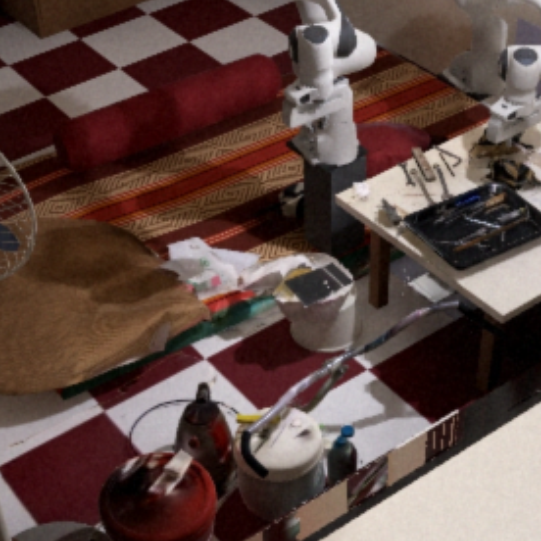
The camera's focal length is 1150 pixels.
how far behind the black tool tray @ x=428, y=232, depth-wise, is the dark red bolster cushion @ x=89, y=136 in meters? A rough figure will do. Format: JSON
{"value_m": 0.8}
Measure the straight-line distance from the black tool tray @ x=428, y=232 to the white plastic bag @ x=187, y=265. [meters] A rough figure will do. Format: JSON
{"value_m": 0.8}
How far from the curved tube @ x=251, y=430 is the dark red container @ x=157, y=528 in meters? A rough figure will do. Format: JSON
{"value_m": 0.3}
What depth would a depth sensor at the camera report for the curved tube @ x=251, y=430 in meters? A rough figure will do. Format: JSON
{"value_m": 2.8}
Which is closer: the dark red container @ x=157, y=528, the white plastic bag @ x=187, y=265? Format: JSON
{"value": "dark red container"}
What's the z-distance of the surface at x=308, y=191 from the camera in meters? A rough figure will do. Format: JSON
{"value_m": 3.7}
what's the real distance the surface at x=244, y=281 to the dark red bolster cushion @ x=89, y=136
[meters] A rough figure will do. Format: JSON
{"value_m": 1.0}
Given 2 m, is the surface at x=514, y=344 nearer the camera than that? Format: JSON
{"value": false}
